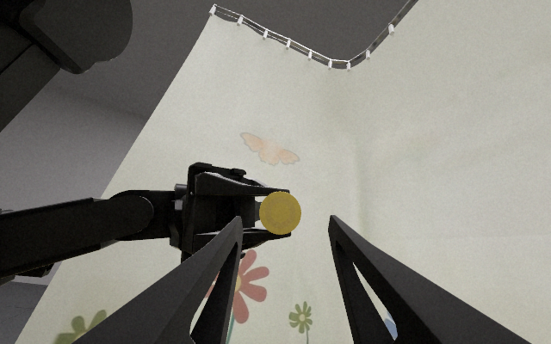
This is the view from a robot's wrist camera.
Question: how do i move the hand so it points straight at the spot at pixel (1,52), left/right and up/down
(in centimeters) Use signs: + is right and down.
Answer: (-27, -10)

Question: remaining fingertip advance to the spot at pixel (1,52) in centimeters?
Answer: 12

Question: Tell me whether the spot at pixel (115,13) is left or right of the end effector.
Answer: left

Question: Exercise: find the lateral displacement from the fingertips to the spot at pixel (58,27). (in centimeters) Positive means right.
Answer: -24

